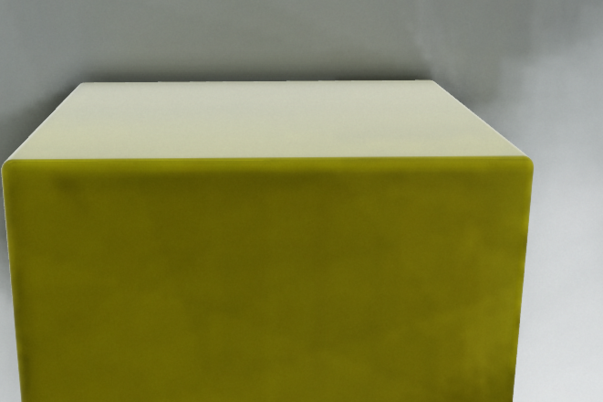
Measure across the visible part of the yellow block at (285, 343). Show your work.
Actual size ~ 4.9 cm
Edges: (16, 346), (518, 342)
Size in pixels = sqrt((518 - 16)**2 + (346 - 342)**2) = 502 px
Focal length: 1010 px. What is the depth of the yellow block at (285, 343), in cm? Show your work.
Distance = focal length * actual size / size in pixels = 1010 * 4.9 / 502 = 9.9 cm
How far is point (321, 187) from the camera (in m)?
0.093
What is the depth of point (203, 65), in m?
0.138
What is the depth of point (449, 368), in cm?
9.9
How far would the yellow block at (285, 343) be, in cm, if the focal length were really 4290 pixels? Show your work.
Distance = focal length * actual size / size in pixels = 4290 * 4.9 / 502 = 41.9 cm
